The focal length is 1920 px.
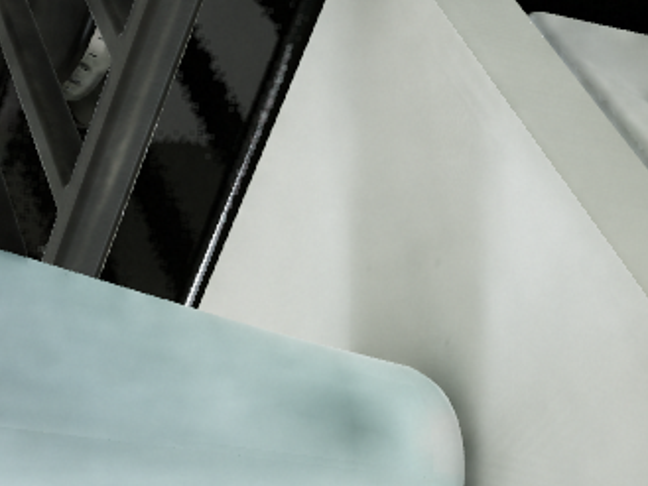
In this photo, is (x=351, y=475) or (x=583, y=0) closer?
(x=351, y=475)

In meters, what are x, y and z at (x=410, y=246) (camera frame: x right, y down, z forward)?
(0.020, 0.001, 0.446)

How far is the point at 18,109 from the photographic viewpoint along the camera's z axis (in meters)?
0.833

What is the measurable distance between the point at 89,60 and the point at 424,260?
11.04 inches

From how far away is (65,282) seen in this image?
378 mm

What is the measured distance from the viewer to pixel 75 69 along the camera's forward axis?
694 millimetres

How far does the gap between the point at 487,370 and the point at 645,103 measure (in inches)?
3.15

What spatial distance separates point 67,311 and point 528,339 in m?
0.096

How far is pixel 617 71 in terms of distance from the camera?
0.456 metres

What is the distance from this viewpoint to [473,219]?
422mm

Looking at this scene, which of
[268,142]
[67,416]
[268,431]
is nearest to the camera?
[67,416]

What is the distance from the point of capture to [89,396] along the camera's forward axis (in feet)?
1.178

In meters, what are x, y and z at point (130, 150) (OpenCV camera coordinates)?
(-0.054, -0.026, 0.536)

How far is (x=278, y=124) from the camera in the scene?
1.707 ft

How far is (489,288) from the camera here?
41.3cm

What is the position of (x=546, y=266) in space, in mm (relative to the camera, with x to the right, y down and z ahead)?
(46, 5, 394)

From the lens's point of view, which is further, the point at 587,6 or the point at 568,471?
the point at 587,6

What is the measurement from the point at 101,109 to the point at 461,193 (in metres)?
0.149

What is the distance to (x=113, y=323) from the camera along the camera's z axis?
373mm

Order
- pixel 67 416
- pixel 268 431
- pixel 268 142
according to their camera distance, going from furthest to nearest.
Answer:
pixel 268 142
pixel 268 431
pixel 67 416

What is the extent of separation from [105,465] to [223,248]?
18.8 centimetres

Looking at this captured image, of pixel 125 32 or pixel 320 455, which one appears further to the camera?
pixel 125 32

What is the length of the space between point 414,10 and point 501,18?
2.1cm
